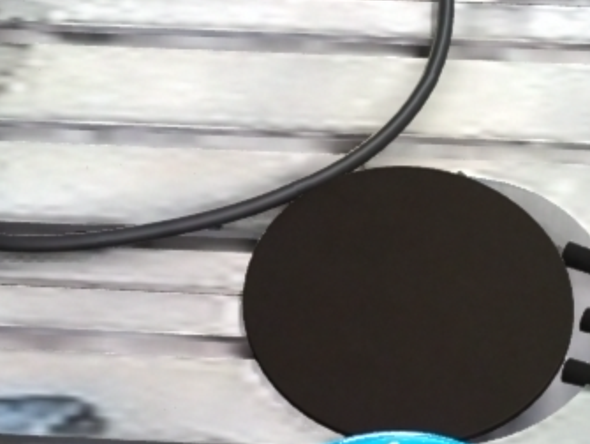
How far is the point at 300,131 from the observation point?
1.575 m

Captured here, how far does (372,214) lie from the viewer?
1.547m

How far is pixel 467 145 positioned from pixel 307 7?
7.5 centimetres

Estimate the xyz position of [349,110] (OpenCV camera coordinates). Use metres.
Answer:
(0.017, -0.035, 1.578)

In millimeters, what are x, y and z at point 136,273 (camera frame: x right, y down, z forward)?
(-48, 16, 1544)

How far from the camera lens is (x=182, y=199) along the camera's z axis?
5.121ft

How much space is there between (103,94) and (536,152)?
13.7 centimetres

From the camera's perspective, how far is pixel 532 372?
1.506 meters

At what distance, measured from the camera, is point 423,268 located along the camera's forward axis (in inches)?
60.34

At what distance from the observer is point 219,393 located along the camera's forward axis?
1.514 meters

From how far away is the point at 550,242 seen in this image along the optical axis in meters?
1.535

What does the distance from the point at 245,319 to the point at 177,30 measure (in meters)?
0.122

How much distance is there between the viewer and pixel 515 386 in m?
1.503

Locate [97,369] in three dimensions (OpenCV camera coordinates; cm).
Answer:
(-5.9, 4.4, 152.3)

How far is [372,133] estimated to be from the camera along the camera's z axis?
157.2cm

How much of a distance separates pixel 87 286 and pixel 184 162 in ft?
0.179
